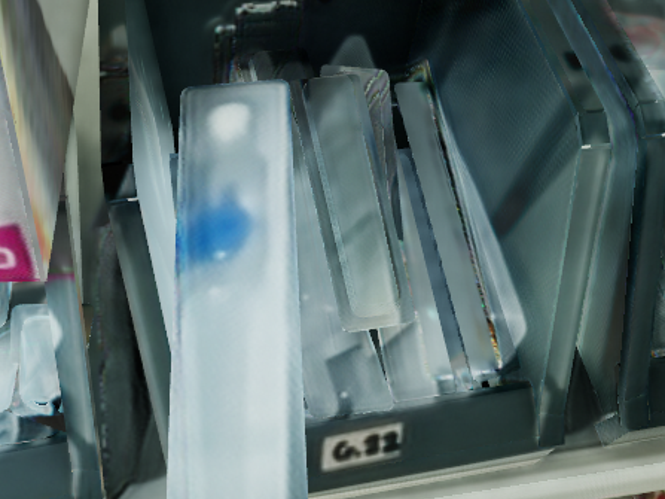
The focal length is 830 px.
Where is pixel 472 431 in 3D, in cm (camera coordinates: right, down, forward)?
(4.5, 5.8, 26.8)

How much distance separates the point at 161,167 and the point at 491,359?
132 millimetres

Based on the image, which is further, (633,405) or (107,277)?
(107,277)

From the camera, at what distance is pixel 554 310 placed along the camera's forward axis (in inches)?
10.10

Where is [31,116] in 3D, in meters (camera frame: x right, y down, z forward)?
(-0.061, -0.027, 0.165)

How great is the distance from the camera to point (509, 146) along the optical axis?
0.918 ft

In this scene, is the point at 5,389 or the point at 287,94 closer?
the point at 287,94

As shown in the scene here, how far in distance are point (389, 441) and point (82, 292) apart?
13.7 centimetres

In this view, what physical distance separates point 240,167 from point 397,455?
0.121 metres

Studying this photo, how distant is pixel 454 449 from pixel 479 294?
0.058 metres

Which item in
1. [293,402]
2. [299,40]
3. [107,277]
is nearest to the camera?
[293,402]

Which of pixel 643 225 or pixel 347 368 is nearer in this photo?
pixel 643 225

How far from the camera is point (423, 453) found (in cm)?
26.4

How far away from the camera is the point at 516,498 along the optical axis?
30.1 centimetres

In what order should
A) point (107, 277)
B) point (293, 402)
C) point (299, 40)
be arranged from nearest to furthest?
point (293, 402)
point (107, 277)
point (299, 40)

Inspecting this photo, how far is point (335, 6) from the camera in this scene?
34.5 centimetres

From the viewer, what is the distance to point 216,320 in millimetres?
169

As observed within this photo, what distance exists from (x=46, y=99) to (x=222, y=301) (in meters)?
0.061

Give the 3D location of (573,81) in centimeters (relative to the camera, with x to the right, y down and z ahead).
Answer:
(6.9, -4.8, 24.4)

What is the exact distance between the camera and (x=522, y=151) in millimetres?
270

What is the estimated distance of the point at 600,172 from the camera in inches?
9.37

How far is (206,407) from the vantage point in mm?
161

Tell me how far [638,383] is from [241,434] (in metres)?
0.164
